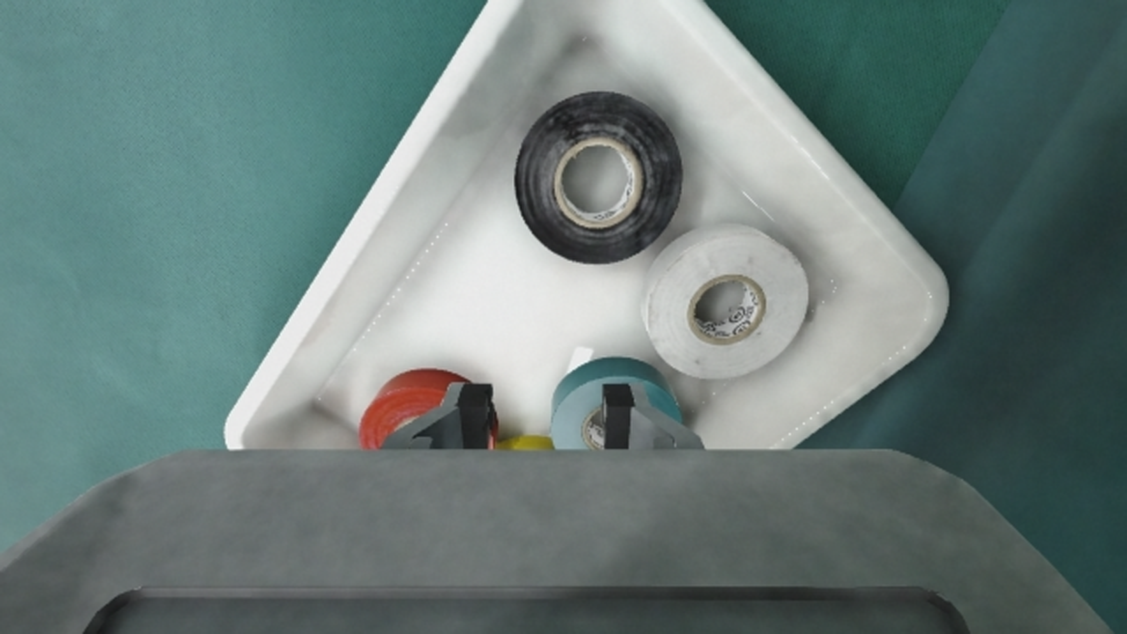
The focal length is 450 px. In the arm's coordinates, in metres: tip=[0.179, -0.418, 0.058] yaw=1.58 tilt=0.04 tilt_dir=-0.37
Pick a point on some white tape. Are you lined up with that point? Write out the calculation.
White tape: at (772, 328)
Going straight down, the gripper lands at: (554, 312)
Offset right in the image ≈ 0.107 m
Offset up in the image ≈ -0.001 m
Image right, in the arm's axes = (cos(yaw), sin(yaw)) = (cos(1.58), sin(1.58)) = (-0.009, 1.000)
Image up, in the arm's axes = (-sin(yaw), cos(yaw)) = (-1.000, -0.009)
Move = offset right · image right + offset up · image up = 0.107 · (-0.009, 1.000) + (-0.001) · (-1.000, -0.009) = (0.000, 0.107) m
Target = tip + move = (0.179, -0.418) + (0.000, 0.107) = (0.179, -0.311) m
Length of the move = √(0.000² + 0.107²) = 0.107 m
Lined up (within 0.02 m)? 0.107 ≥ 0.02, so no
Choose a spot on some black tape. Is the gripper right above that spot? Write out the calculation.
Black tape: at (659, 173)
Going straight down, the gripper lands at: (554, 312)
Offset right in the image ≈ 0.046 m
Offset up in the image ≈ 0.072 m
Image right, in the arm's axes = (cos(yaw), sin(yaw)) = (cos(1.58), sin(1.58)) = (-0.009, 1.000)
Image up, in the arm's axes = (-sin(yaw), cos(yaw)) = (-1.000, -0.009)
Move = offset right · image right + offset up · image up = 0.046 · (-0.009, 1.000) + 0.072 · (-1.000, -0.009) = (-0.072, 0.045) m
Target = tip + move = (0.179, -0.418) + (-0.072, 0.045) = (0.107, -0.373) m
Length of the move = √((-0.072)² + 0.045²) = 0.085 m
Lined up (within 0.02 m)? 0.085 ≥ 0.02, so no
